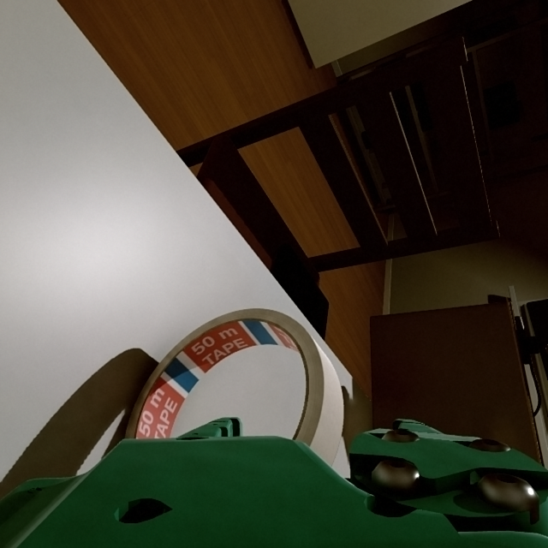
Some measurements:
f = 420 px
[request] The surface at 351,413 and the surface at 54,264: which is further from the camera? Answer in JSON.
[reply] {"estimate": "surface at 351,413"}
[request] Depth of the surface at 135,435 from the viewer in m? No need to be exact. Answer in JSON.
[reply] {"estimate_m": 0.17}
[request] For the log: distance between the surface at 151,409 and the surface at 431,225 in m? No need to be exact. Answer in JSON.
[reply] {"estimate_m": 0.84}
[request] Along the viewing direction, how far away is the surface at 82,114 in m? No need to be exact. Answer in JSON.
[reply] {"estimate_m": 0.19}
